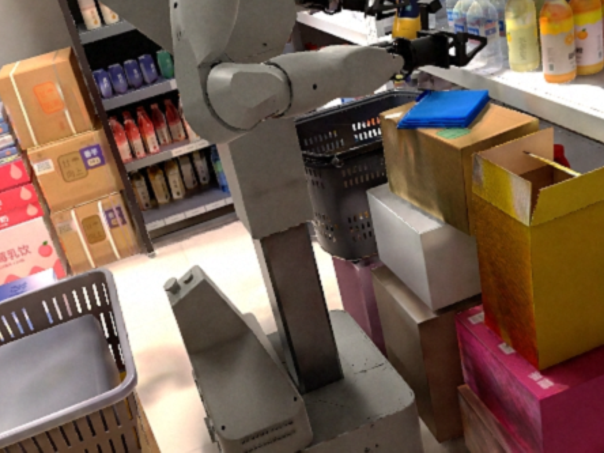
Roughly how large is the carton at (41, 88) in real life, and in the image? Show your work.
Real size ≈ 40.1 cm
Edge pixels: (32, 57), (57, 140)
Size in pixels = √((57 − 32)² + (140 − 57)²) = 87 px
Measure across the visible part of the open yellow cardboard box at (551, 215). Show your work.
Real size ≈ 50.2 cm
Edge pixels: (551, 126), (551, 365)
Size in pixels = 365 − 126 = 239 px
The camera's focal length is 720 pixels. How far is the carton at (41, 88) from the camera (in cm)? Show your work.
Distance from the camera = focal length × real size ÷ size in pixels = 720 × 40.1 ÷ 87 = 331.9 cm
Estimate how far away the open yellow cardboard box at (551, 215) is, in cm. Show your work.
Distance from the camera = focal length × real size ÷ size in pixels = 720 × 50.2 ÷ 239 = 151.2 cm
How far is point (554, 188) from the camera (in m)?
1.292
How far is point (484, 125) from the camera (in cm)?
158.1
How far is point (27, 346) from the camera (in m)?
1.317
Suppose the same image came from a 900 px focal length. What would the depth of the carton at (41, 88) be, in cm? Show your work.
Distance from the camera = focal length × real size ÷ size in pixels = 900 × 40.1 ÷ 87 = 414.8 cm
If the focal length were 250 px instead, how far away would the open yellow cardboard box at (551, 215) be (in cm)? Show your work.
Distance from the camera = focal length × real size ÷ size in pixels = 250 × 50.2 ÷ 239 = 52.5 cm
